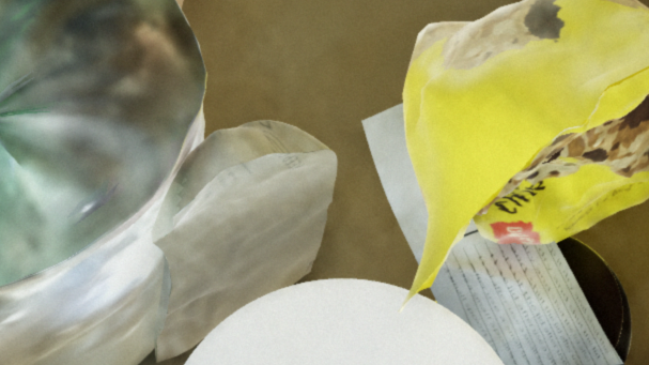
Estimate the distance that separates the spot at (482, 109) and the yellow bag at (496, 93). 0.4 cm
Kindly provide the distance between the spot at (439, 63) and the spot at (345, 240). 15.6 cm
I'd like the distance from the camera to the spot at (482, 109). 79.7 cm
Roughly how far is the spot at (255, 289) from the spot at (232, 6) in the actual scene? 8.6 cm
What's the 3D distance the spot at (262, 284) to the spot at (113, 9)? 14.8 cm
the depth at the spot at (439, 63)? 83.7 cm
